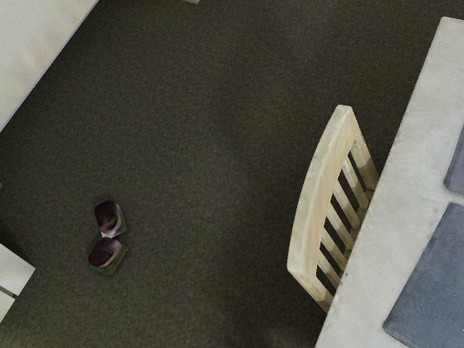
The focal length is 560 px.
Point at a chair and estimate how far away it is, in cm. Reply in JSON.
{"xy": [302, 248], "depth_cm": 112.1}
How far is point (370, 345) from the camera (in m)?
1.123
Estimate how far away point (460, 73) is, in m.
1.398
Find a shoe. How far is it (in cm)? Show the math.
Location: (106, 246)
Endpoints: (93, 247), (119, 263)
Span in the image = √((119 - 93)² + (263 - 247)²) = 31 px
Real span ≈ 11.5 cm
Depth = focal length × real span / span in the image = 560 × 11.5 / 31 = 207.7 cm
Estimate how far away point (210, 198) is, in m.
2.211
